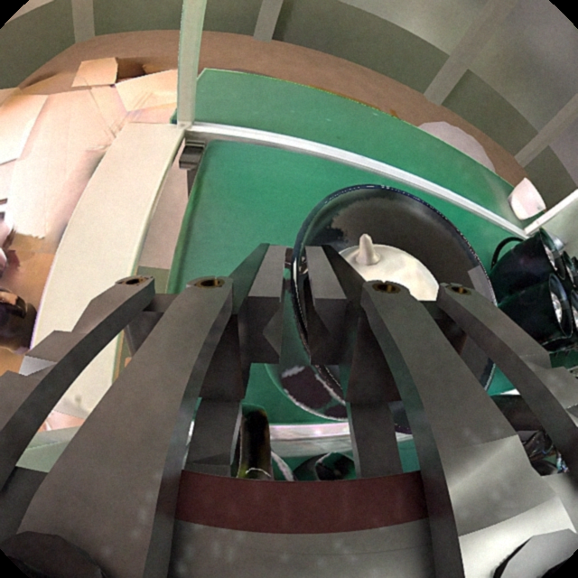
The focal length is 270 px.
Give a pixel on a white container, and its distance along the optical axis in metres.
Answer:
(527,200), 0.687 metres

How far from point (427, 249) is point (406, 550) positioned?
0.587 feet

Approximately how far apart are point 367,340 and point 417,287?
8.9 centimetres

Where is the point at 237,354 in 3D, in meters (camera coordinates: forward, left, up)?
(0.053, 0.011, -0.013)

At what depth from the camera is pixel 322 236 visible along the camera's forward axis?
0.149 m

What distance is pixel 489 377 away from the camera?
4.25 inches

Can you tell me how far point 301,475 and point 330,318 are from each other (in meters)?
0.302

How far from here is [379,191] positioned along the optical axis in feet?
0.453

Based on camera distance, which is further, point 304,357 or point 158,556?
point 304,357

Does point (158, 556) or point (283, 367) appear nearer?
point (158, 556)

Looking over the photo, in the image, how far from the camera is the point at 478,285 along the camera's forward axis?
0.140 meters

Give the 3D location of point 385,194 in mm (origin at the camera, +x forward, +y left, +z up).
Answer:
(141, -55, 54)

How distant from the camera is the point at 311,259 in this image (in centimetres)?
9.6

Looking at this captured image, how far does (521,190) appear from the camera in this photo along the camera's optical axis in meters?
0.702

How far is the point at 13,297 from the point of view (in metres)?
0.303

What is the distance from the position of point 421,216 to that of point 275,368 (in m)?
0.132

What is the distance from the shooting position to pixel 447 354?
0.096 ft

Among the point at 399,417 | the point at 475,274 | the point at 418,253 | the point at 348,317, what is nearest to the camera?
the point at 348,317
